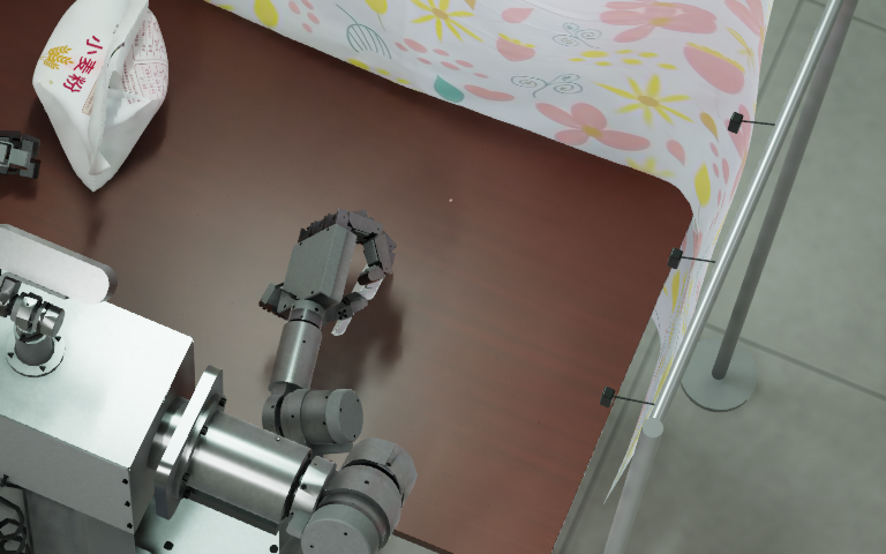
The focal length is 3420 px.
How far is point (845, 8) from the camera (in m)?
4.140
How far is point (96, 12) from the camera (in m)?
4.466
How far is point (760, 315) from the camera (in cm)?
533.9
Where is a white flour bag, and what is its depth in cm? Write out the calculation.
Pixel: (107, 91)
Opposite edges: (45, 46), (153, 117)
Apparent span = √((153 - 45)² + (117 - 46)²) = 129 px
Real span ≈ 16.8 cm
Depth = focal length × real span / apparent span = 3420 × 16.8 / 129 = 445.4 cm
